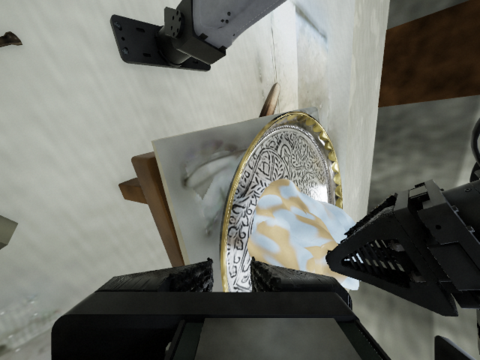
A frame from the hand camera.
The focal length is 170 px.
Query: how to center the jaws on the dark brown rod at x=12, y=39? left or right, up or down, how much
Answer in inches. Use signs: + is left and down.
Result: [11.8, -9.9]
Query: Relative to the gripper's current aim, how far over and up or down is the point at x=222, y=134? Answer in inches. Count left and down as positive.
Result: [0.5, -4.2]
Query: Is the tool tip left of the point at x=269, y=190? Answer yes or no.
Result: Yes
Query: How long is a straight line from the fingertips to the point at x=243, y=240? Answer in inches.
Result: 2.5
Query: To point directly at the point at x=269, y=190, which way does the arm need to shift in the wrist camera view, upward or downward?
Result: up
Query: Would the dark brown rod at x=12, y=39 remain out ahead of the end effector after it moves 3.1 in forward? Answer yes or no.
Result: Yes
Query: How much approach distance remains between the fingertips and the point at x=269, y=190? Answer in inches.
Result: 2.6
